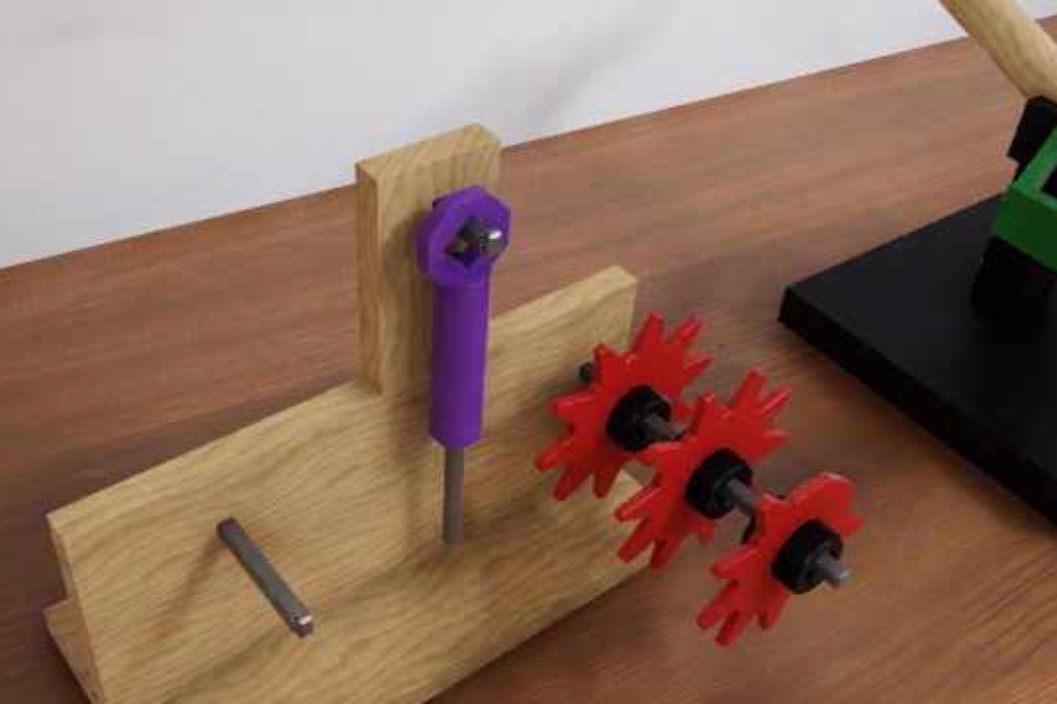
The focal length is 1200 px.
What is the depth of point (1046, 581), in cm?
47.9
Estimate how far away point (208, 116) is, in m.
0.61
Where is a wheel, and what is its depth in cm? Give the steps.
Location: (699, 484)
Endpoints: (618, 556), (783, 385)
Apparent size = sqrt((783 - 618)^2 + (556 - 385)^2) = 238 px
Physical size ≈ 8.3 cm
Distance from the camera = focal length * physical size / apparent size = 1200 * 8.3 / 238 = 41.8 cm
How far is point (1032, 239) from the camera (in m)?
0.45
